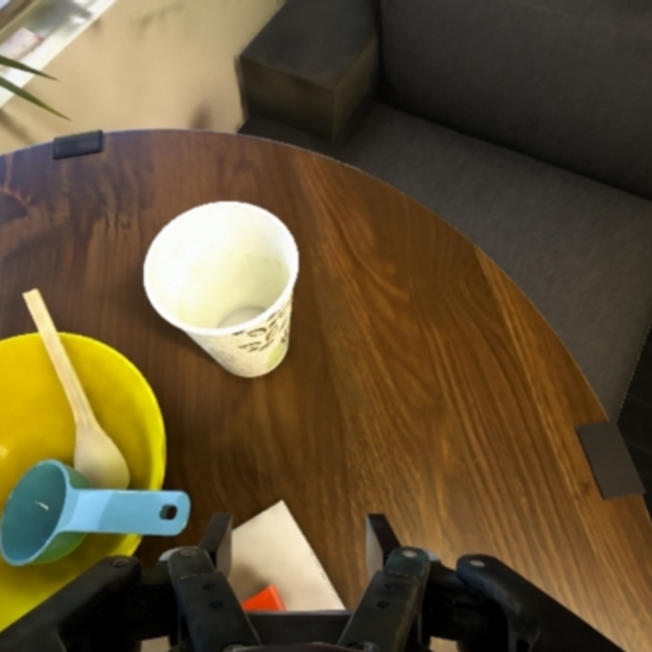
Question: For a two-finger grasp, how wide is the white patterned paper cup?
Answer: 96 mm

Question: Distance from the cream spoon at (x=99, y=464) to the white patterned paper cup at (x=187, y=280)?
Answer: 133 mm

